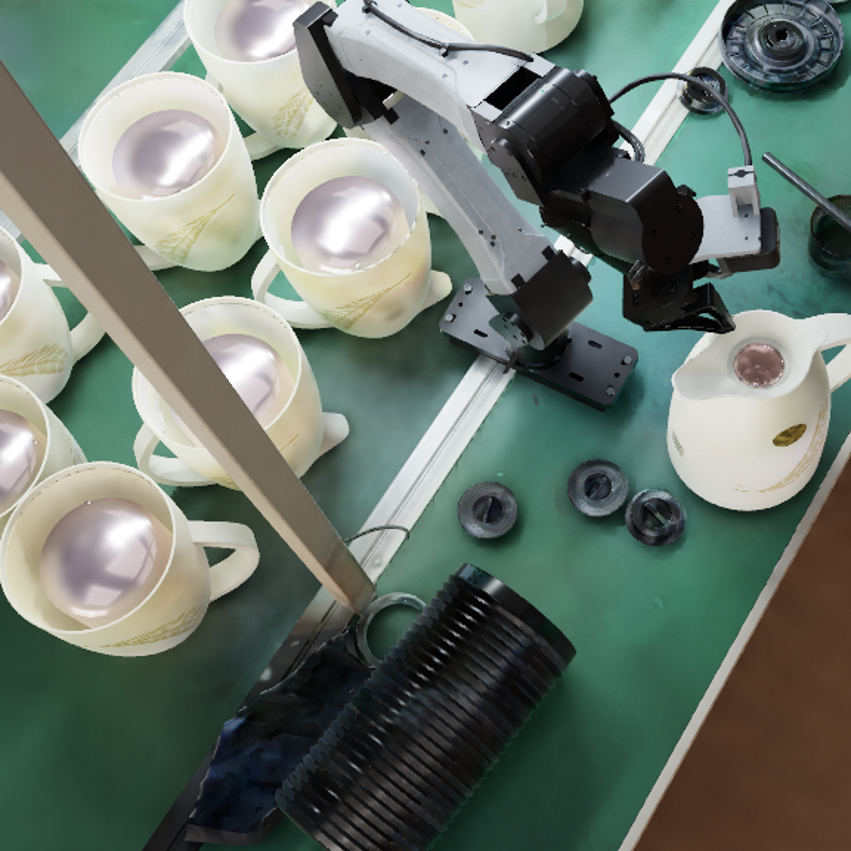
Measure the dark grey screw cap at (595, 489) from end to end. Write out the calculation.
Real size ~ 5.8 cm
Opposite edges: (577, 508), (618, 467)
Size in pixels = sqrt((618 - 577)**2 + (508 - 467)**2) = 58 px
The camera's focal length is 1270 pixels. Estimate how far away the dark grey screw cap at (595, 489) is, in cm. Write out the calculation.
Depth = focal length * real size / size in pixels = 1270 * 5.8 / 58 = 127.0 cm
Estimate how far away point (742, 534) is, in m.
1.225
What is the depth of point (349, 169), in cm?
125.0
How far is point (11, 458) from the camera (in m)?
1.120
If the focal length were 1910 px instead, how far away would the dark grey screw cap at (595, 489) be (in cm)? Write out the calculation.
Depth = focal length * real size / size in pixels = 1910 * 5.8 / 58 = 191.0 cm
